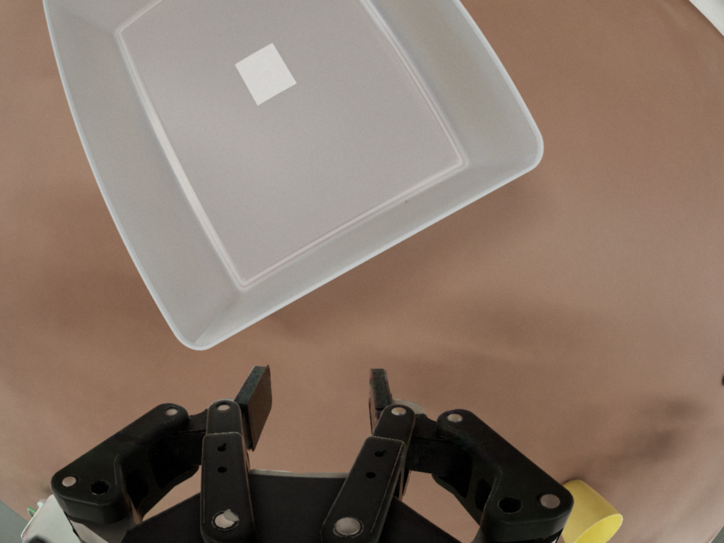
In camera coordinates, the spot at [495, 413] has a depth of 31.9 cm.
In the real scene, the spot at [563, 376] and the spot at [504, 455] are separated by 29.2 cm, point to point.
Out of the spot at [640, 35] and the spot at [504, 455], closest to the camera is the spot at [504, 455].
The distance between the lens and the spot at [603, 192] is 28.3 cm.
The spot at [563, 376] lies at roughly 31.6 cm from the camera.
